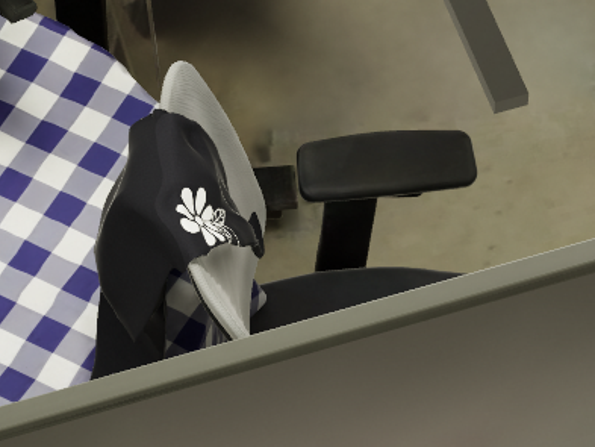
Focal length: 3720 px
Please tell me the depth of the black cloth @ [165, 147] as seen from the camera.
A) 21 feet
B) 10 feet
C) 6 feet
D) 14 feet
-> D)
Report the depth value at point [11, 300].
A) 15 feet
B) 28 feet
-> A)
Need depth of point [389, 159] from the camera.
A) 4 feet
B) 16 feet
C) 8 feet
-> B)
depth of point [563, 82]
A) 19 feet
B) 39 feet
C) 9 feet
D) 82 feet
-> A)
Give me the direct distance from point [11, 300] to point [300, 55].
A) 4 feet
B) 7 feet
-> A)
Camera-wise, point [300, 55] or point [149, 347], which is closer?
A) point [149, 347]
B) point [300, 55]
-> A)
